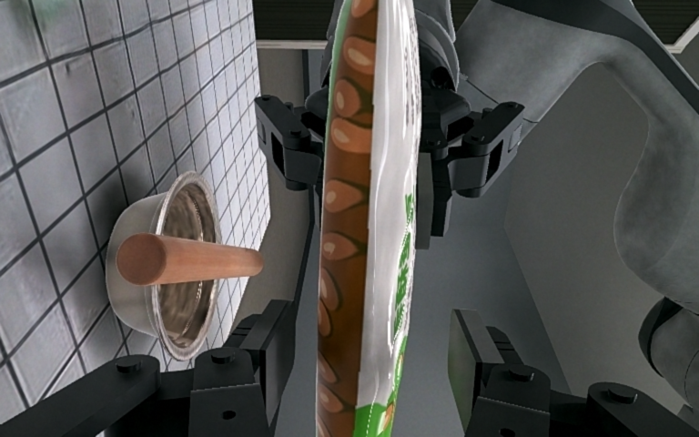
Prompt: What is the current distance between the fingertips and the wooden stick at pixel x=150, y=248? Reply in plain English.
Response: The wooden stick sits 145 millimetres from the gripper's fingertips.

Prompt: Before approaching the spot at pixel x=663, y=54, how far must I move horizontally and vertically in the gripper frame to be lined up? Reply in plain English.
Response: To center the spot at pixel x=663, y=54 on the tool axis, the gripper moves 202 millimetres to the right and 111 millimetres up.

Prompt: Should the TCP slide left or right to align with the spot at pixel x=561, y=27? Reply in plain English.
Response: Relative to the gripper, the spot at pixel x=561, y=27 is on the right.

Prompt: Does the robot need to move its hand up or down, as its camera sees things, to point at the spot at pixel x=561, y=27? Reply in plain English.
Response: Aiming the end effector at the spot at pixel x=561, y=27 requires, in the camera image, a move up.

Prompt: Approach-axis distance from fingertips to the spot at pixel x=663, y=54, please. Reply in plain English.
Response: The approach depth from the fingertips to the spot at pixel x=663, y=54 is about 249 millimetres.

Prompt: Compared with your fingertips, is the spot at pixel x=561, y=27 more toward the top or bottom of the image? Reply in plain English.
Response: The spot at pixel x=561, y=27 is closer to the top edge than the fingertips.

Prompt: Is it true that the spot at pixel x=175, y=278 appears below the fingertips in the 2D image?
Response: No.

